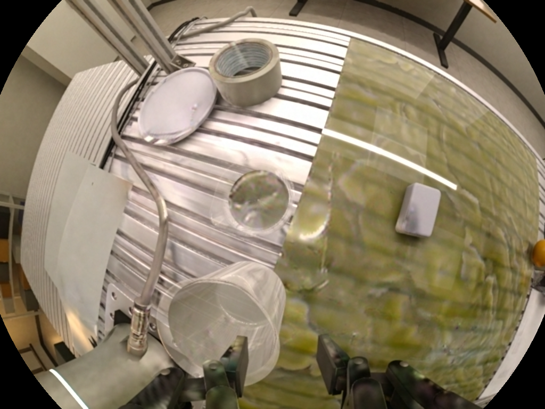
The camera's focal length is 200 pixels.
> How far back from the lens is the clear cup @ (269, 191)? Round it.
By my estimate, the clear cup @ (269, 191) is 19 cm from the camera.
> How far from the white round plate @ (160, 123) is the clear cup @ (269, 191)? Round it.
A string stretched from the clear cup @ (269, 191) to the white round plate @ (160, 123) would measure 23 cm.
> How broad is the clear cup @ (269, 191)? Round it.
To fit around the clear cup @ (269, 191), the fingers should spread 7 cm.
